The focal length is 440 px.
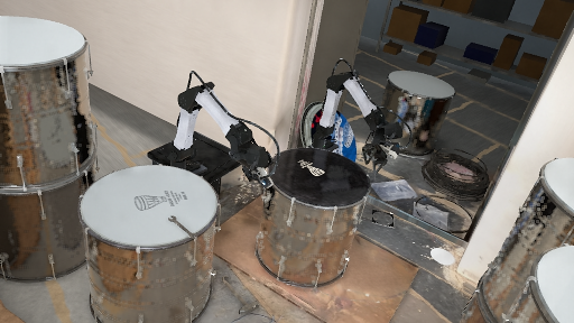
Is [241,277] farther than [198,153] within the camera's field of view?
No

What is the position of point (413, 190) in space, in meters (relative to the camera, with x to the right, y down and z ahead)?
(0.766, 0.174, 2.651)

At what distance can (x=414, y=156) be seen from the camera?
3.036m

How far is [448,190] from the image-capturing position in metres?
2.708

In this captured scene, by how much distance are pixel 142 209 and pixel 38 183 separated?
0.370 meters

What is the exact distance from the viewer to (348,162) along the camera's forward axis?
1.933 m

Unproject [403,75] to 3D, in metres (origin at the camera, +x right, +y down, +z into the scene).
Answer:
(0.815, -0.602, 3.065)

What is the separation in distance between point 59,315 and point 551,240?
162.3 centimetres

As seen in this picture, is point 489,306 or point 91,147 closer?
point 489,306

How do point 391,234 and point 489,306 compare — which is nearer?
point 489,306

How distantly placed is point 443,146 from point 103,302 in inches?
100.75

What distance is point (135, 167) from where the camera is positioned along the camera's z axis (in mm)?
1667

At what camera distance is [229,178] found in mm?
2487

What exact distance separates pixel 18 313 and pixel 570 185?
183.6cm

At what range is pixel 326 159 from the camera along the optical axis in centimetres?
192.3

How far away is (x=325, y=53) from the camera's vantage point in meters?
2.546

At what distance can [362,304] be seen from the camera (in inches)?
72.39
